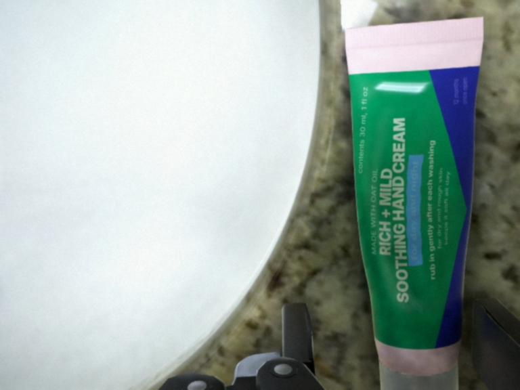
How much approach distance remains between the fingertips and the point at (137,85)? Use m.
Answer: 0.142
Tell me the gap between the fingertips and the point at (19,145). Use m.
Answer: 0.229
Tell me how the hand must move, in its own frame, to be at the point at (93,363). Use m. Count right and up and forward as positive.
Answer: -0.117, -0.052, 0.067
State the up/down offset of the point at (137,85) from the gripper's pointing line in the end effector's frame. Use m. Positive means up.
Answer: 0.073
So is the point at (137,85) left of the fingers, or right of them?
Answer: left
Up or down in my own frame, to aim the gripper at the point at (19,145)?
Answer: up
